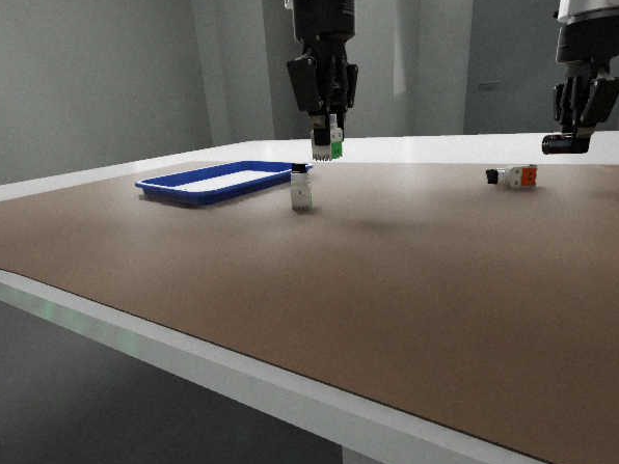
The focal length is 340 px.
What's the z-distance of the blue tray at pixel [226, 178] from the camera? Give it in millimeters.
852
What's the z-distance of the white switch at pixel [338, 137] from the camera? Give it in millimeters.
455
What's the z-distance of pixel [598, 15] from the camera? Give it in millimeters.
437
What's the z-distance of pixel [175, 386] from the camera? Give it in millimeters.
1227
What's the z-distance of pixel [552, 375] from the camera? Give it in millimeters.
192
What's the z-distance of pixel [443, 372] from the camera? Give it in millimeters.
198
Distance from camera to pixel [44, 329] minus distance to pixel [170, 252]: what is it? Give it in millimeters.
1222
